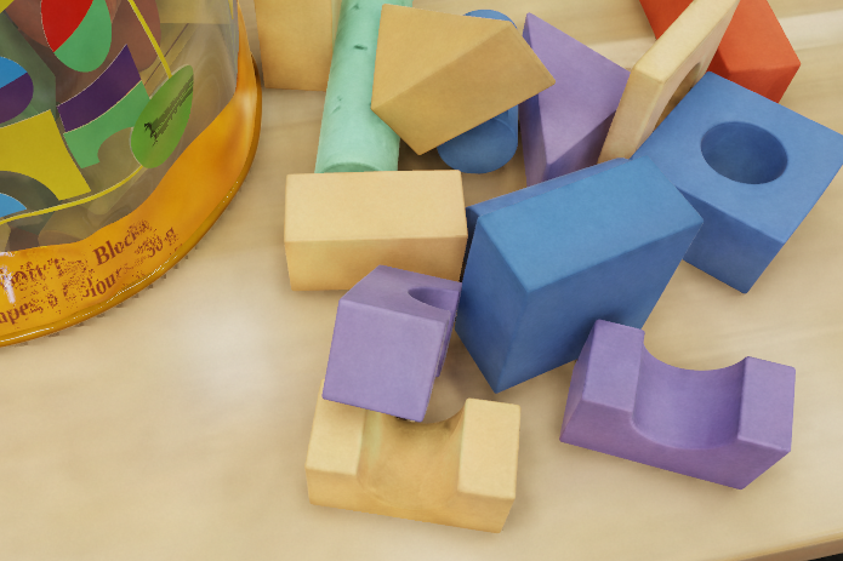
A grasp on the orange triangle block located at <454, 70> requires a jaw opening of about 2.1 in.
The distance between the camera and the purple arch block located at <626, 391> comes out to 11.6 in.
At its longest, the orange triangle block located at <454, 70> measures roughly 2.9 in.
